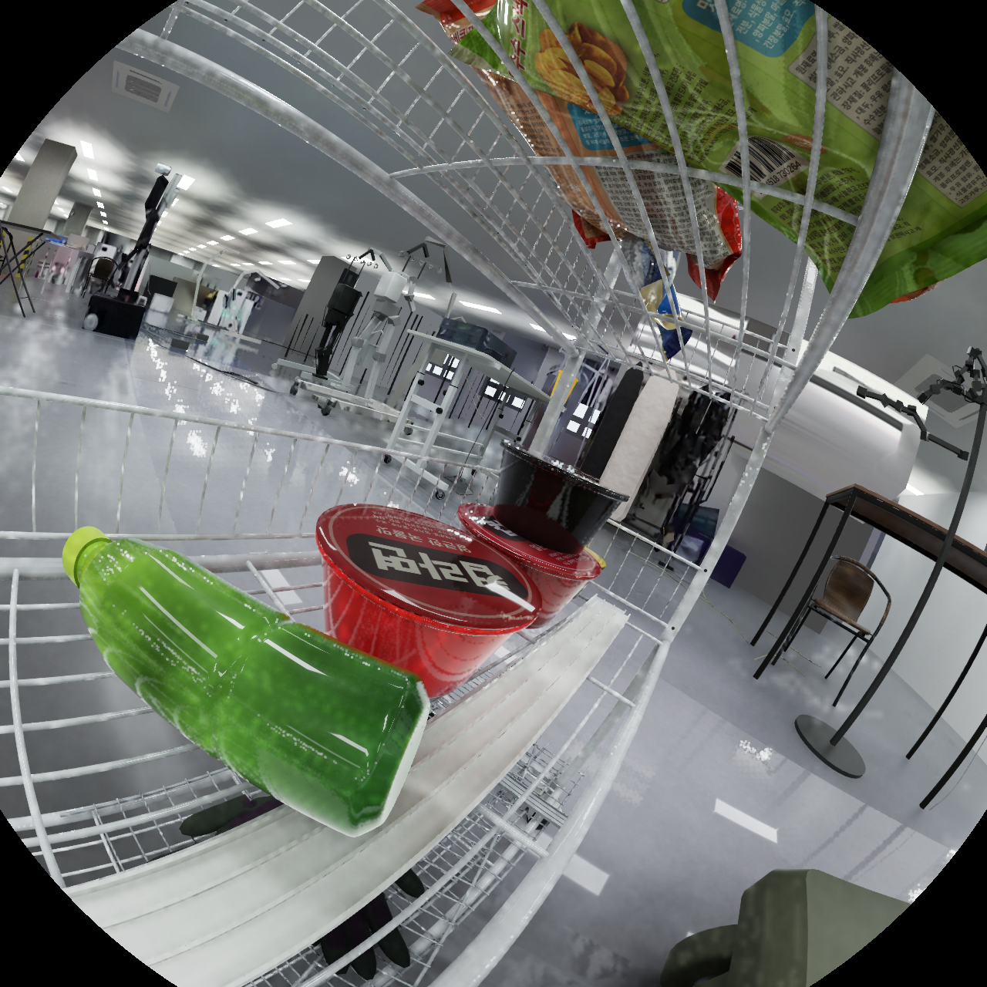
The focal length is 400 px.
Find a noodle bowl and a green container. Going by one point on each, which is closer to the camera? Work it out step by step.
Noodle bowl: pixel (566, 492), depth: about 30.4 cm
Green container: pixel (134, 597), depth: about 9.3 cm
Depths: 9.3 < 30.4
Closer: green container
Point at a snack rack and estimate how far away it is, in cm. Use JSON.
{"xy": [786, 392], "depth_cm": 24.2}
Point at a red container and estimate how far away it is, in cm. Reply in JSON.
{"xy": [408, 604], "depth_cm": 15.7}
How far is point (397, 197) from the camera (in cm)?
20.2
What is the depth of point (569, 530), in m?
0.318
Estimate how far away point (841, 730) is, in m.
0.912
